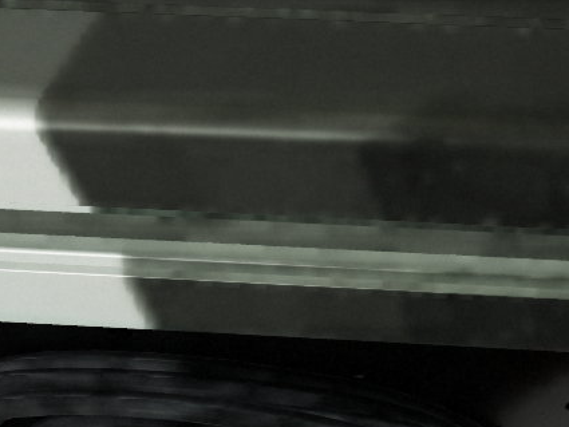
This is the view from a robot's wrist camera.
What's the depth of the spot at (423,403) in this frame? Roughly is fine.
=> 21 centimeters
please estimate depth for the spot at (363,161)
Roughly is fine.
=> 8 centimeters
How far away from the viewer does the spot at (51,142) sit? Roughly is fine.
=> 8 centimeters
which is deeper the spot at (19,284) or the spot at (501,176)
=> The spot at (19,284)
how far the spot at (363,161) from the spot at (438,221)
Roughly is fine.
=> 1 centimeter
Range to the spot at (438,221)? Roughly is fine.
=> 9 centimeters
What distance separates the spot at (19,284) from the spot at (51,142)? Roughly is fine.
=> 3 centimeters
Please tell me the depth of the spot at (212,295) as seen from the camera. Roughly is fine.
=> 10 centimeters
